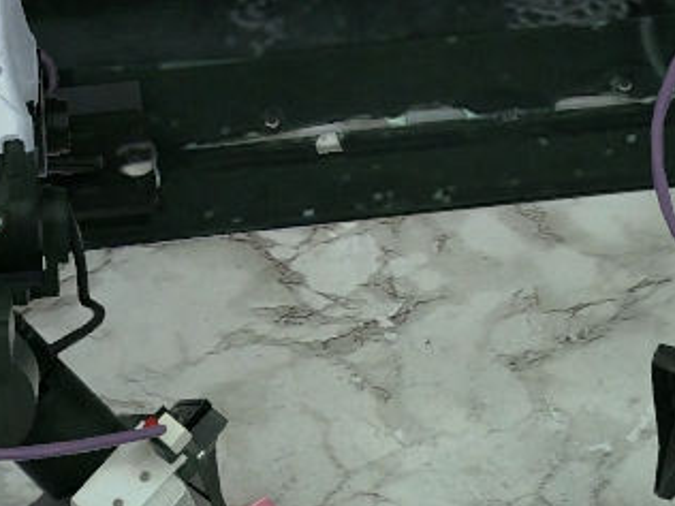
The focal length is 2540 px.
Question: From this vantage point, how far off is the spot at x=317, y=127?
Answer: ~5.6 ft

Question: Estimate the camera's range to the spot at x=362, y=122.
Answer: ~5.6 ft

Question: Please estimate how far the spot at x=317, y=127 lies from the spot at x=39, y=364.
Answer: ~1.4 ft

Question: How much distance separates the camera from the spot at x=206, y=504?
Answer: ~4.7 ft

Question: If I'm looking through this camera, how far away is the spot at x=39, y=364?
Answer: ~4.4 ft

